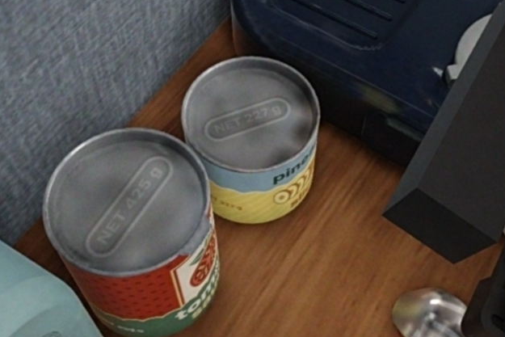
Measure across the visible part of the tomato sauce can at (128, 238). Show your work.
Physical size ≈ 6.3 cm
Edge pixels: (71, 274), (210, 188)
Size in pixels = √((210 − 71)² + (274 − 188)²) = 163 px
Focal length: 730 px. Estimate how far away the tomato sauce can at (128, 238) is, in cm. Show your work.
Distance from the camera = focal length × physical size ÷ size in pixels = 730 × 6.3 ÷ 163 = 28.2 cm
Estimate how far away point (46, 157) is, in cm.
37.2
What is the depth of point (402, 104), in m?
0.370
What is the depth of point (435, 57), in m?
0.387
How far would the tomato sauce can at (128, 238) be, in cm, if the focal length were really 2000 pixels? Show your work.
Distance from the camera = focal length × physical size ÷ size in pixels = 2000 × 6.3 ÷ 163 = 77.3 cm
